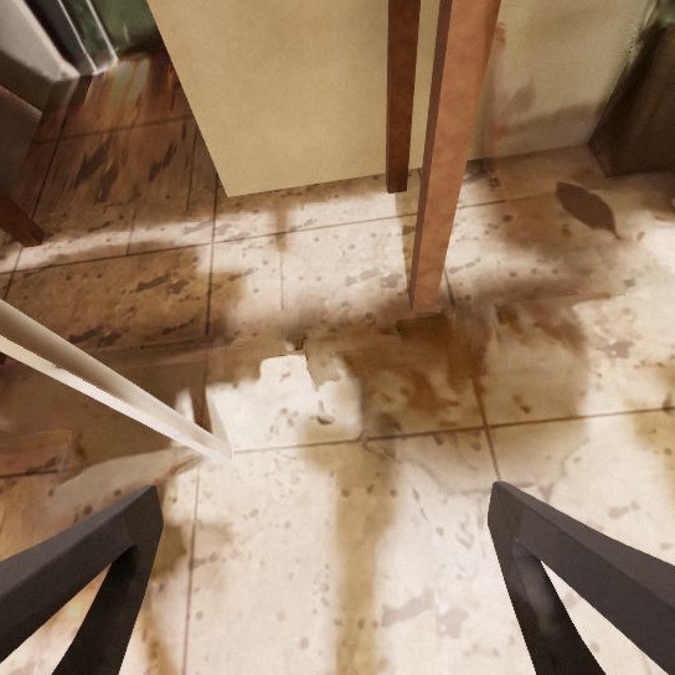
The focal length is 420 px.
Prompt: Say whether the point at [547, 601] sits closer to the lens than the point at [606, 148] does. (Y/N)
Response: Y

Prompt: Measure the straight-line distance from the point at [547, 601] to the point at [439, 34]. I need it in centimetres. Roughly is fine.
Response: 51 cm

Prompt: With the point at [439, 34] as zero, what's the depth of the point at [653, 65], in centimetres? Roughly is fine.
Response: 37 cm

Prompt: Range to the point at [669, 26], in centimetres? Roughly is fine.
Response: 77 cm

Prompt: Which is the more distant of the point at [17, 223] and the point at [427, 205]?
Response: the point at [17, 223]

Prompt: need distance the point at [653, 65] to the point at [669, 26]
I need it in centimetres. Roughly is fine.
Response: 6 cm

